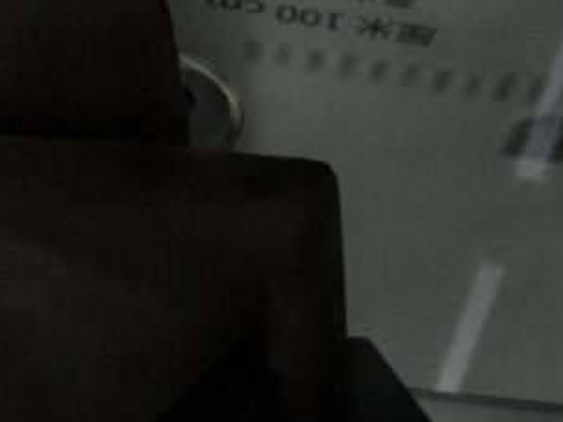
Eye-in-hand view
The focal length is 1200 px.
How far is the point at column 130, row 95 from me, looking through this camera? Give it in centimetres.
15.3 centimetres

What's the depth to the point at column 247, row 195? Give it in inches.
5.7 inches

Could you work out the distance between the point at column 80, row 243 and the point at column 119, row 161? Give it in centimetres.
1.3 centimetres

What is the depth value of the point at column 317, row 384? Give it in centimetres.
14.8 centimetres

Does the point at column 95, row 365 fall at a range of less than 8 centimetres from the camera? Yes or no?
no

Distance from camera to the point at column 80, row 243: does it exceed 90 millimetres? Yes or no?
yes

